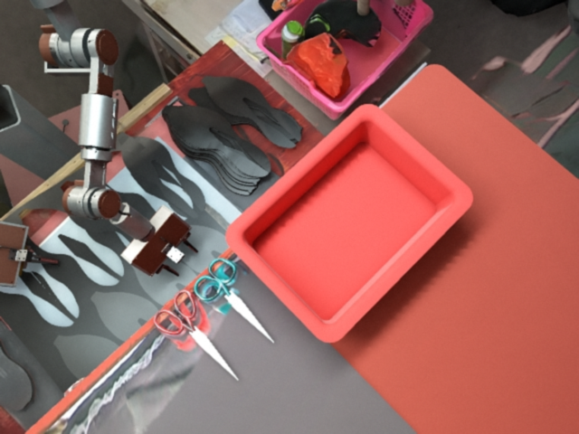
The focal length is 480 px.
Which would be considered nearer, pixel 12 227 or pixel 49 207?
pixel 12 227

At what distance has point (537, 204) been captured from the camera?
0.913 metres

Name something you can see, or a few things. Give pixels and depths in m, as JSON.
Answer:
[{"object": "white cutting board", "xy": [73, 232], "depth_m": 1.276}, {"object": "red basket", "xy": [352, 211], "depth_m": 0.911}]

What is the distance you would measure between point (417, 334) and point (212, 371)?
37.4 centimetres

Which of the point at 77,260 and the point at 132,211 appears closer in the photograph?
the point at 132,211

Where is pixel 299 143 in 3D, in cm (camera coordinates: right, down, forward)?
(3.0, -21.1, 136.7)

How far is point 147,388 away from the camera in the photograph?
2.773 feet

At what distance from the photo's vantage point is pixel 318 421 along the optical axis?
32.59 inches

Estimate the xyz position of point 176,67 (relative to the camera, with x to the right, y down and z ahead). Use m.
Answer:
(-0.518, -0.688, 2.196)

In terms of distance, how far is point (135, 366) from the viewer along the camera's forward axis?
85.4cm

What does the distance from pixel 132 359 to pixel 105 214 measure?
0.987ft

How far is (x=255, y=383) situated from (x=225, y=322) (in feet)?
0.394

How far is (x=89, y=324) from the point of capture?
47.94 inches

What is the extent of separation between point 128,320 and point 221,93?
67.6cm

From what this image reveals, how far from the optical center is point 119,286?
1238 mm

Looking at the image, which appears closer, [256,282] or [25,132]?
[256,282]

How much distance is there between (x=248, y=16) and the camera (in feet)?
5.560

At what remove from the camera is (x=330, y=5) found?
1.523 meters
